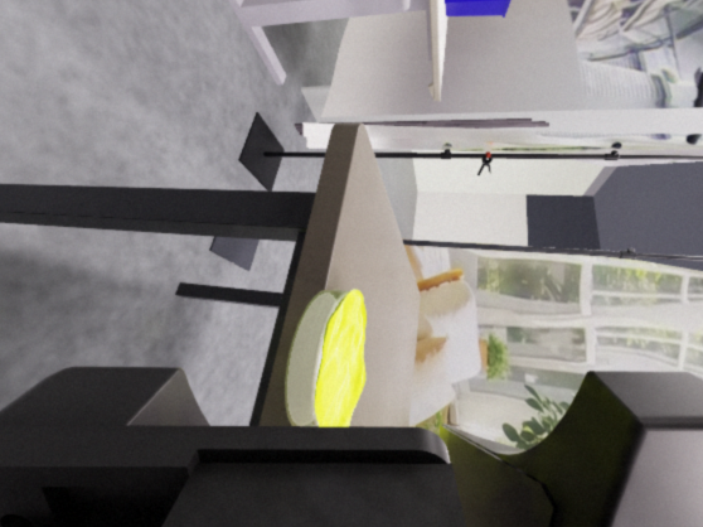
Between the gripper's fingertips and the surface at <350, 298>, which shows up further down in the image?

The gripper's fingertips.

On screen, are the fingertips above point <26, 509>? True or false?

True.

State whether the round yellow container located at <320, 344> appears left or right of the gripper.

left

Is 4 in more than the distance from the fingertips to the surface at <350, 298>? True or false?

True.

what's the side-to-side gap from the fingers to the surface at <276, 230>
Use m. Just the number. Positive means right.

-0.101

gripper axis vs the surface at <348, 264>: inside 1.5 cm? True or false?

False.

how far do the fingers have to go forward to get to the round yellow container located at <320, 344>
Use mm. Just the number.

37

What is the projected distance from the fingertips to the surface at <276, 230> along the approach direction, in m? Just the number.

0.193

